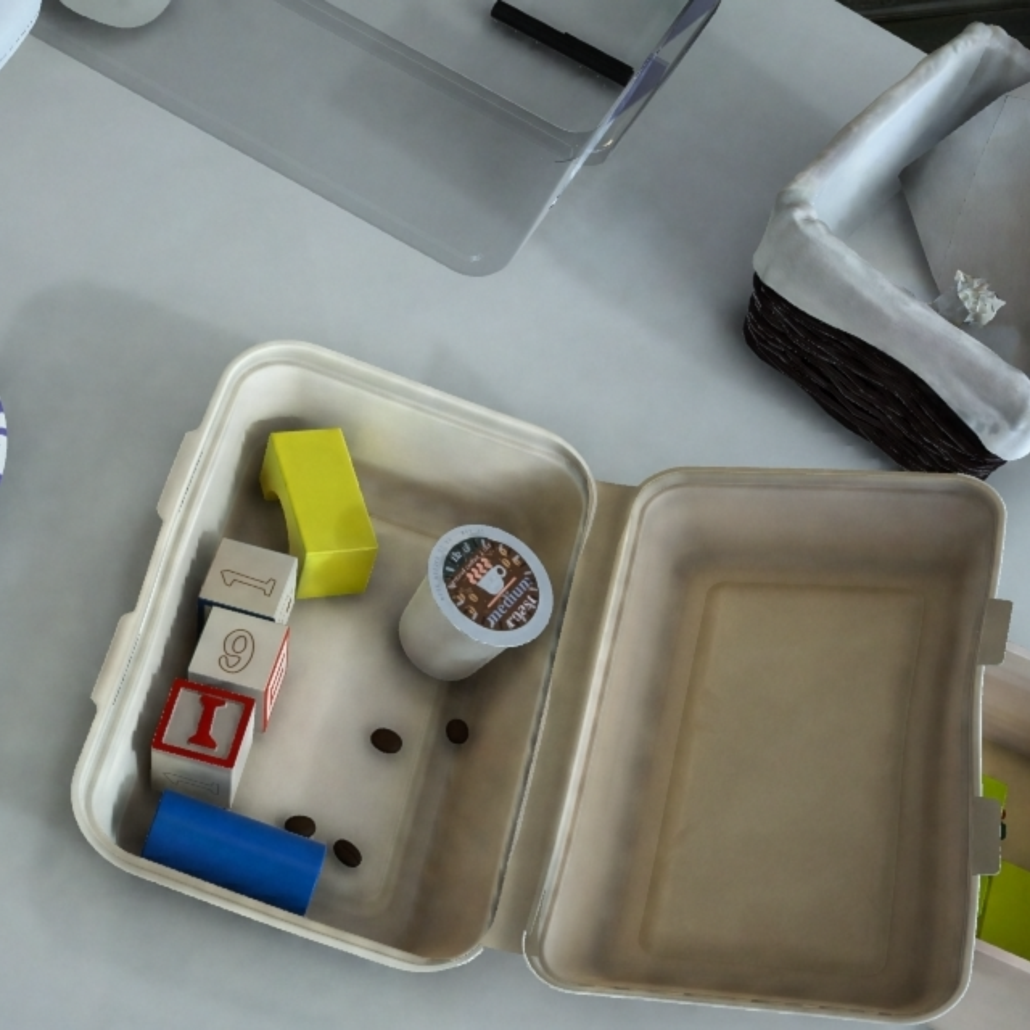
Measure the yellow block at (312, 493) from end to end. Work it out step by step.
Physical size: about 6.7 cm
Edge pixels: (293, 431), (343, 593)
Apparent size = sqrt((343 - 293)^2 + (593 - 431)^2) = 170 px
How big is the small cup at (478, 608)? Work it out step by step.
Physical size: about 6.1 cm
Edge pixels: (446, 680), (513, 535)
Apparent size = sqrt((513 - 446)^2 + (680 - 535)^2) = 160 px
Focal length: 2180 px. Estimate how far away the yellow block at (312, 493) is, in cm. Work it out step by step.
Distance = focal length * physical size / apparent size = 2180 * 6.7 / 170 = 85.9 cm
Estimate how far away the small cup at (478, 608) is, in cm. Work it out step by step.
Distance = focal length * physical size / apparent size = 2180 * 6.1 / 160 = 83.1 cm
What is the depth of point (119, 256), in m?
0.929
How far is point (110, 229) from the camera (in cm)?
93.6
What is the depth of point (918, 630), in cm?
80.8
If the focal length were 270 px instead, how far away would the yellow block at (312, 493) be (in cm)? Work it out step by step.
Distance = focal length * physical size / apparent size = 270 * 6.7 / 170 = 10.6 cm
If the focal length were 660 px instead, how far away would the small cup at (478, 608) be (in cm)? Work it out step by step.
Distance = focal length * physical size / apparent size = 660 * 6.1 / 160 = 25.2 cm
